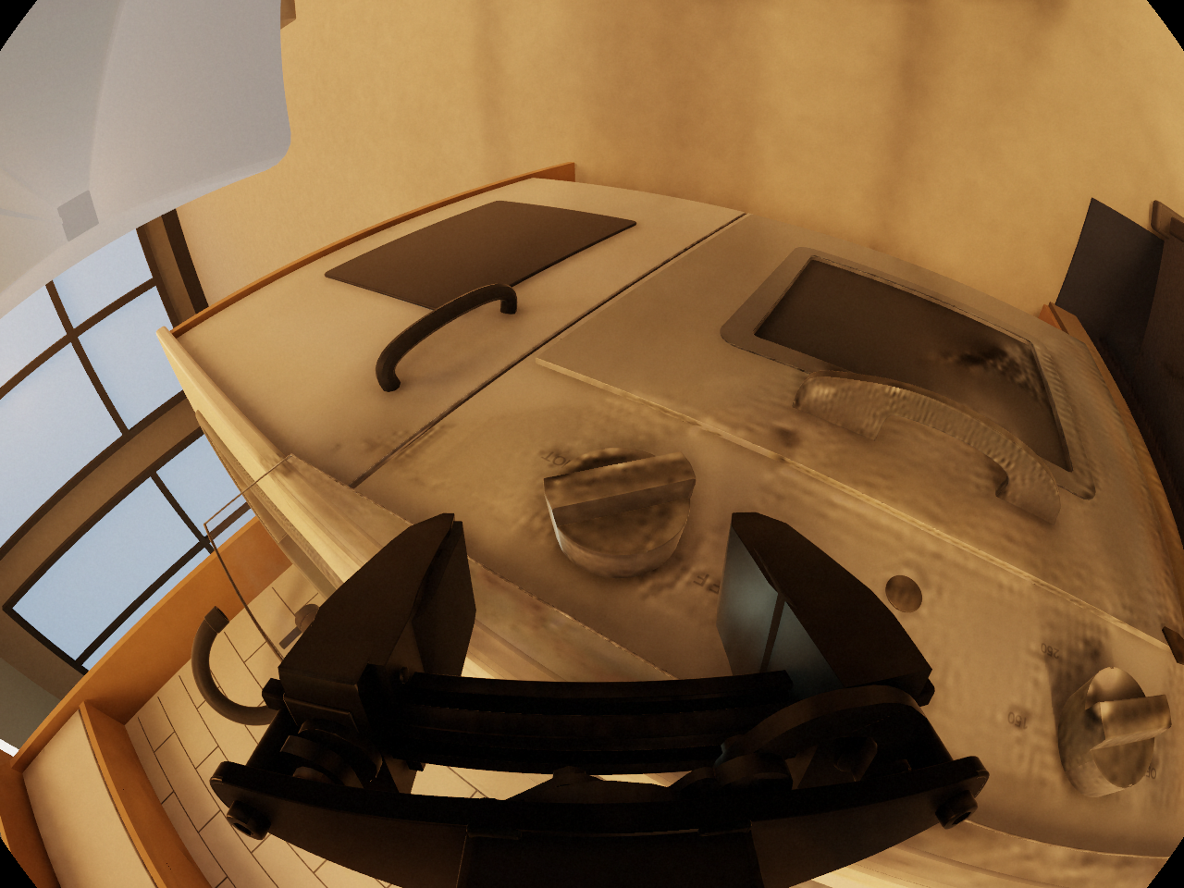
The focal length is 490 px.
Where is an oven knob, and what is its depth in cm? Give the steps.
Location: (596, 509)
Endpoints: (549, 512), (689, 512)
Size in the image = 689 − 549 = 140 px
True size ≈ 3.9 cm
Depth = focal length × true size / size in the image = 490 × 3.9 / 140 = 13.7 cm
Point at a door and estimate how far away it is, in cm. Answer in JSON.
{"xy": [477, 285], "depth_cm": 27.9}
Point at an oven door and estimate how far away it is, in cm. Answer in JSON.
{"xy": [910, 401], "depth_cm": 15.4}
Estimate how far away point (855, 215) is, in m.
0.427
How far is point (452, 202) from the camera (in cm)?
45.1
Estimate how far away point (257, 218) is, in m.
1.237
